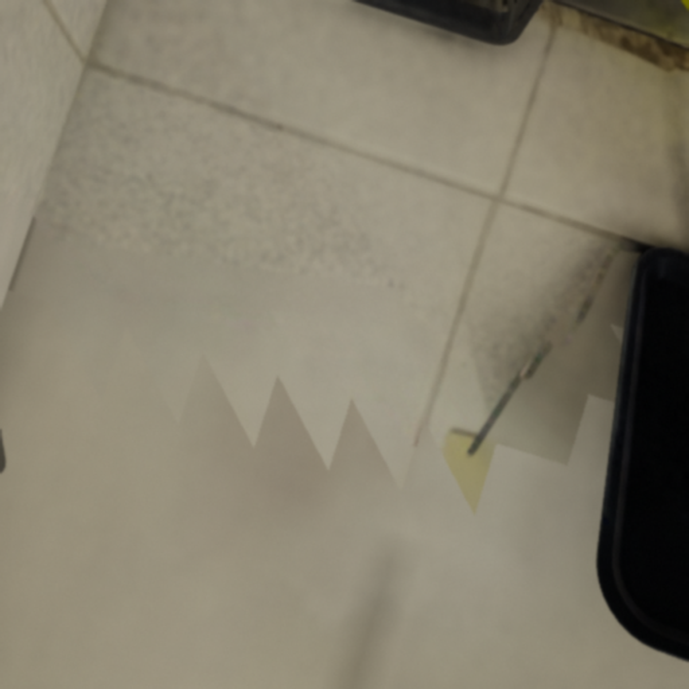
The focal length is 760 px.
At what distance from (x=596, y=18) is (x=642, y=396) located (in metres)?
0.347

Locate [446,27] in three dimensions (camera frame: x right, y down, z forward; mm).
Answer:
(89, -276, 661)

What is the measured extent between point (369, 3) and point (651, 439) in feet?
1.427

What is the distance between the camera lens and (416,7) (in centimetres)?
65.5

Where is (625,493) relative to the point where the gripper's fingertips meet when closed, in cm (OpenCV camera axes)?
(20.6, 10.2, 48.0)

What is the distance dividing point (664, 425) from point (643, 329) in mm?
89

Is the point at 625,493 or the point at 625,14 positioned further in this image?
the point at 625,14

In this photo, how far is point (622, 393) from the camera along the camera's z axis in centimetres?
58.8

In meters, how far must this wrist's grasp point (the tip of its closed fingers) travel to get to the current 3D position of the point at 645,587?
0.522

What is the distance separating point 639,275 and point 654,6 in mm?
251

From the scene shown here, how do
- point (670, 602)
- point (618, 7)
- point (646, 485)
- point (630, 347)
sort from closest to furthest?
1. point (670, 602)
2. point (646, 485)
3. point (630, 347)
4. point (618, 7)

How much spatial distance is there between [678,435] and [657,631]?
16.5 cm

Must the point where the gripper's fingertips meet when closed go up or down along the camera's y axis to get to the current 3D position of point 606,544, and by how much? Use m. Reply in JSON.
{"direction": "down", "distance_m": 0.129}

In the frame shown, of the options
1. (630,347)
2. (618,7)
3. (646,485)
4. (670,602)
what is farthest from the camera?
(618,7)

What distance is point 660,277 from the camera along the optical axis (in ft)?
2.226

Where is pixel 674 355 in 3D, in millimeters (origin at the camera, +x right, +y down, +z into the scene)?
(280, 10, 642)

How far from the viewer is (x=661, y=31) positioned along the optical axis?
688 mm

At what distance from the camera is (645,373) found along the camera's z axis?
24.58 inches

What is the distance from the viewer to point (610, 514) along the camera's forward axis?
53.4 centimetres

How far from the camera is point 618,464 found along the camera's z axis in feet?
1.822

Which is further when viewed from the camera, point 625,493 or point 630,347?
point 630,347

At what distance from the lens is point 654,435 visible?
0.597 metres

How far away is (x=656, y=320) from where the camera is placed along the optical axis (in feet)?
2.151

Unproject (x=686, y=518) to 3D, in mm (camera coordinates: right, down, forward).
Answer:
(257, 131, 567)

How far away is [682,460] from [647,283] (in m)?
0.164
